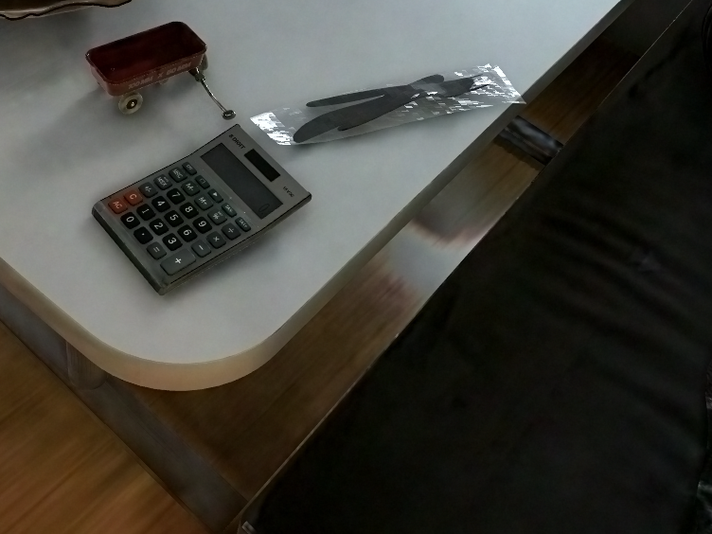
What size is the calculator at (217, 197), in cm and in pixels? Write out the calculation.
True size ~ 14.5 cm
Endpoints: (123, 252), (278, 163)
Size in the image = sqrt((278 - 123)**2 + (252 - 163)**2) = 179 px
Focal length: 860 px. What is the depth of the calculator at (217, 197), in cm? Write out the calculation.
Depth = focal length * true size / size in the image = 860 * 14.5 / 179 = 69.7 cm
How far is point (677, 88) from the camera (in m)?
1.235
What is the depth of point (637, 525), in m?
0.777
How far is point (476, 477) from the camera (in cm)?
78.9
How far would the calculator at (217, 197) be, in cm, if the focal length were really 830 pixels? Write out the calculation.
Depth = focal length * true size / size in the image = 830 * 14.5 / 179 = 67.2 cm
